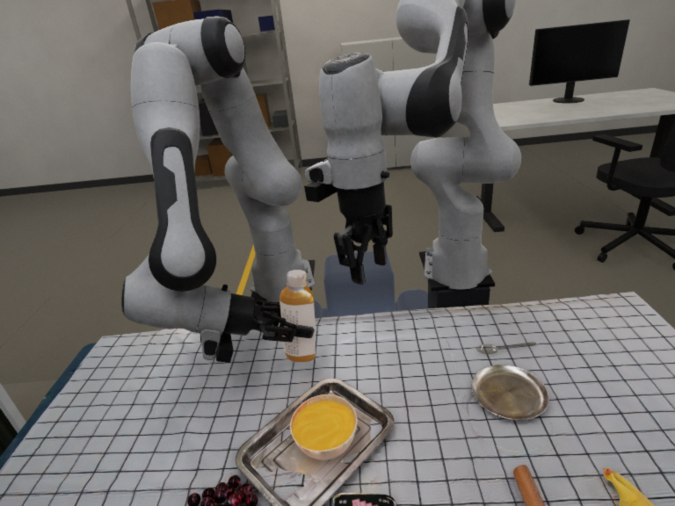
I want to know how far the dark grapes at (212, 499) is from the fruit drink bottle at (300, 298). Use centimeters. Number only. -> 35.1
Identify the one closer to the camera: the fruit drink bottle at (300, 298) or the dark grapes at (212, 499). -> dark grapes
What's the range from the camera to the yellow rubber chicken at (623, 489)? Use centimeters. Number only. -> 60.9
Measure how far the silver plate at (516, 400) and the yellow rubber chicken at (623, 489) are from each other. Use centimeters. Number only. -> 21.3
Order the brown wooden rolling pin at (521, 473) and the silver plate at (516, 400) by distance to the camera: which is closest? -> brown wooden rolling pin
If I'm looking through this camera, how far away is the spot at pixel (26, 472)? Use centimeters. Number only. -> 76.1
What depth does the camera see the spot at pixel (78, 494) at? Use centimeters. Number only. -> 71.3
